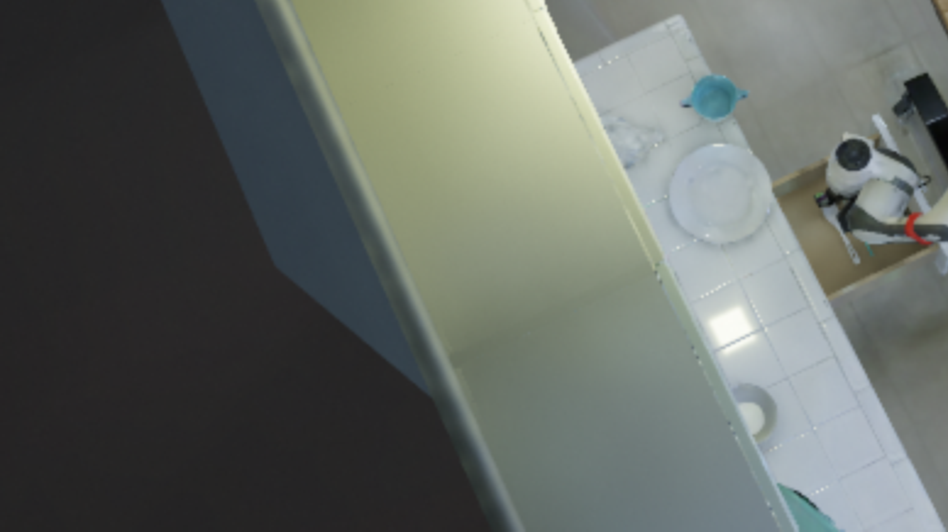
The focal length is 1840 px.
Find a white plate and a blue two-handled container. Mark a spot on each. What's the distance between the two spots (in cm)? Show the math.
White plate: pixel (707, 196), depth: about 379.2 cm
Blue two-handled container: pixel (707, 101), depth: about 385.4 cm
Gap across the image: about 19.8 cm
Depth gap = 385.4 - 379.2 = 6.2 cm
Total distance = sqrt(gap across the image^2 + depth gap^2) = sqrt(19.8^2 + 6.2^2) = 20.7 cm
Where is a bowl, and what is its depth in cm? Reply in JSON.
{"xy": [746, 389], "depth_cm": 363.7}
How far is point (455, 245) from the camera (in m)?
2.381
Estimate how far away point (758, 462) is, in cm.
226.9
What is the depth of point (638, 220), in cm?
237.1
